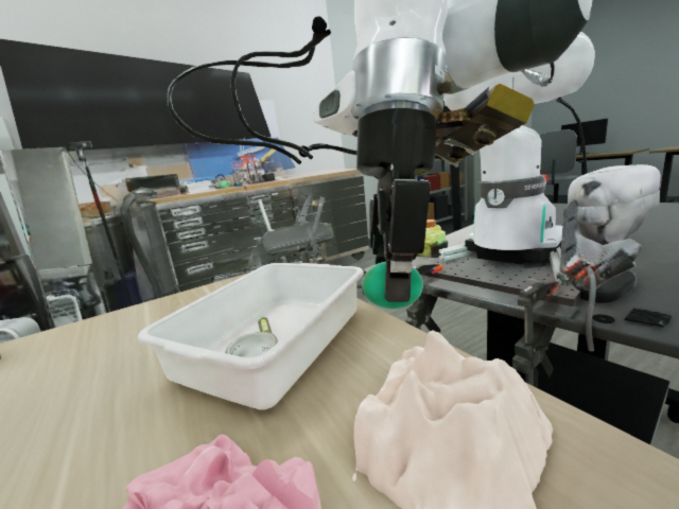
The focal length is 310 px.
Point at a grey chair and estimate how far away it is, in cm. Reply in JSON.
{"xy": [318, 234], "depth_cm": 208.4}
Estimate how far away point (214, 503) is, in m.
0.241
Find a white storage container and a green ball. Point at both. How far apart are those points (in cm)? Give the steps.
White storage container: at (308, 293), depth ≈ 74.5 cm
Green ball: at (377, 282), depth ≈ 29.1 cm
Difference across the image ≈ 12.8 cm
Depth difference = 74.5 - 29.1 = 45.4 cm
Total distance = √(difference across the image² + depth difference²) = √(12.8² + 45.4²) = 47.2 cm
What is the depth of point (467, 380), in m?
0.311
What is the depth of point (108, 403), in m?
0.493
